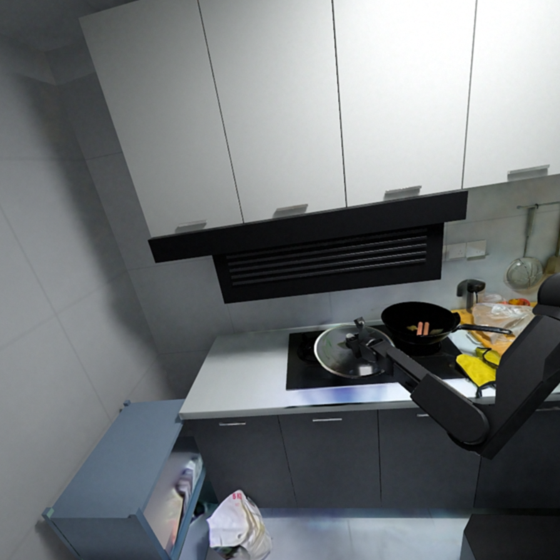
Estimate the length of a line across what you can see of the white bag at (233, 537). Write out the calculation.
True span ≈ 25.8 cm
Edge pixels: (215, 551), (262, 517)
Span in pixels = √((262 − 215)² + (551 − 517)²) = 58 px
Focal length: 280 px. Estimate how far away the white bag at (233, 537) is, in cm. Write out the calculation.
Distance = focal length × true span ÷ span in pixels = 280 × 25.8 ÷ 58 = 124.6 cm
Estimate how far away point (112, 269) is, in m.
1.520
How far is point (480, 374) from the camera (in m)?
1.099
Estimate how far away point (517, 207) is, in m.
1.316
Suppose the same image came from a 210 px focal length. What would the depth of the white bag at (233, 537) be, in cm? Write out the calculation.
Distance = focal length × true span ÷ span in pixels = 210 × 25.8 ÷ 58 = 93.4 cm
